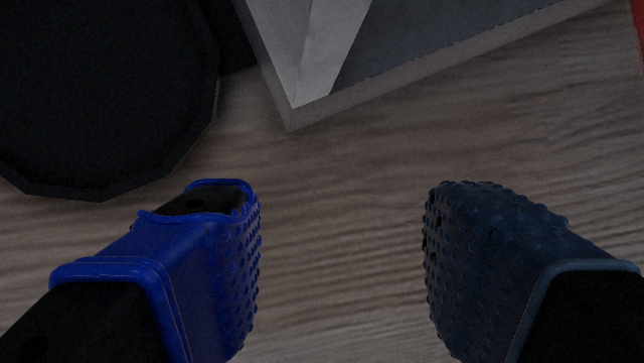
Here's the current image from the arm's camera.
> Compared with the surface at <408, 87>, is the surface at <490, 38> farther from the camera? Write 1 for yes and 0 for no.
0
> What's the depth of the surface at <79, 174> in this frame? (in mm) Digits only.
174
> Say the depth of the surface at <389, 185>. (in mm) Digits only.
192
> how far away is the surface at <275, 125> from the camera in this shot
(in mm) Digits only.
189
